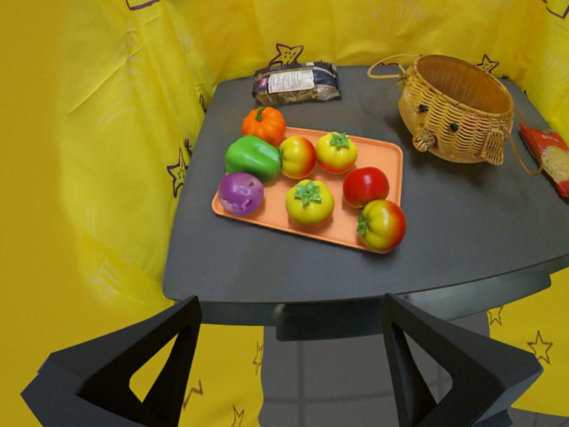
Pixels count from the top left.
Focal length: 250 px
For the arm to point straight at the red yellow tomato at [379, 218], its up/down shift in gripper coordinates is 0.033 m down.
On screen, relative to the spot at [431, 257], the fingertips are lower.
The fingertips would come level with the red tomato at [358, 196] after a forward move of 0.238 m.
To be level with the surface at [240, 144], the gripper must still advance 0.314 m.
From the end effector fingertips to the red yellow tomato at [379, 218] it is 0.223 m.
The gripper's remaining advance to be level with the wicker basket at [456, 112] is 0.251 m.
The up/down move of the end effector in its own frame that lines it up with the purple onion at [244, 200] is 0.035 m down.
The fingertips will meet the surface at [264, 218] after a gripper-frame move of 0.044 m to the left, 0.074 m down and 0.284 m forward.
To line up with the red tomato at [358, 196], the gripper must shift right.
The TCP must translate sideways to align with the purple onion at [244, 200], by 0.071 m to the left.
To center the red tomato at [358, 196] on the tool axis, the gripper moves 0.092 m to the right and 0.019 m down.
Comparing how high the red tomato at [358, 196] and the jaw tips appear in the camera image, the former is higher.
